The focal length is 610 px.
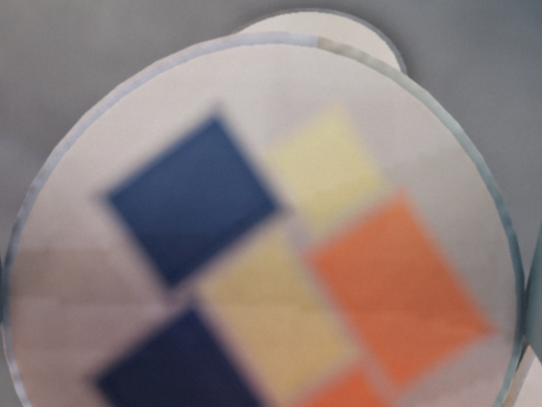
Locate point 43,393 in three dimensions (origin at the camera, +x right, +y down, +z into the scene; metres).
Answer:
(-0.030, 0.025, 0.079)

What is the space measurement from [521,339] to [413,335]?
0.044 feet

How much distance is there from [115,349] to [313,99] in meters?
0.040

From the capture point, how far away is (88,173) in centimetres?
7.1

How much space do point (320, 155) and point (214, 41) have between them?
18 millimetres

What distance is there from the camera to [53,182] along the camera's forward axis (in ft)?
0.234

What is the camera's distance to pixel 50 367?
7.8cm

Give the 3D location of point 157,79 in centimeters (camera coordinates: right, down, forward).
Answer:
(-1.3, -1.4, 6.8)

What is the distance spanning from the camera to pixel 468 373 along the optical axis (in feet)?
0.257

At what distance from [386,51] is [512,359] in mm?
107

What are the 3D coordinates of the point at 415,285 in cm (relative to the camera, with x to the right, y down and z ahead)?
(1.8, 1.0, 7.5)

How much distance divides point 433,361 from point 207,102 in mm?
43

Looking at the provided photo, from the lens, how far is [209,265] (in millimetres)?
74

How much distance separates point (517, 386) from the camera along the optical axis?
0.155m

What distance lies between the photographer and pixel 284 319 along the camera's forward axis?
7.6 cm

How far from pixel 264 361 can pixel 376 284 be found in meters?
0.017

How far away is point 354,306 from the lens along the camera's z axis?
0.076 metres

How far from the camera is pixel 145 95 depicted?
0.225 ft
